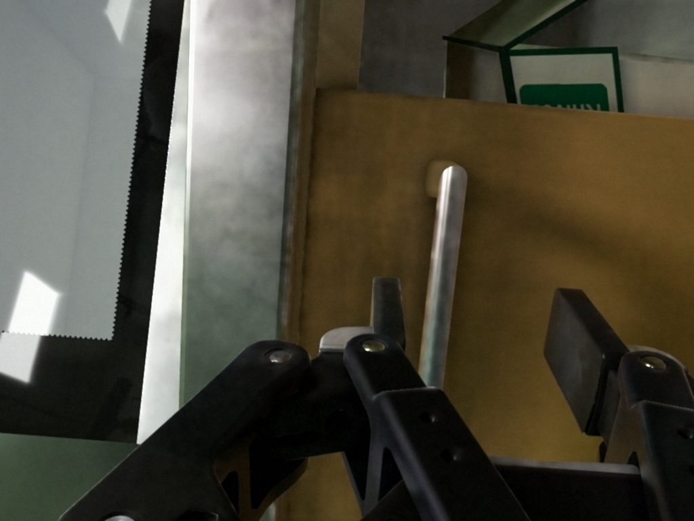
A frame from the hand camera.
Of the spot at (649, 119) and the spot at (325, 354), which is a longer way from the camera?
spot at (649, 119)
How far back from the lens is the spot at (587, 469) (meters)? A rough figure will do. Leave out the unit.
0.10
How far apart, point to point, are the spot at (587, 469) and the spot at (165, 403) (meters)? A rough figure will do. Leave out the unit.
0.32
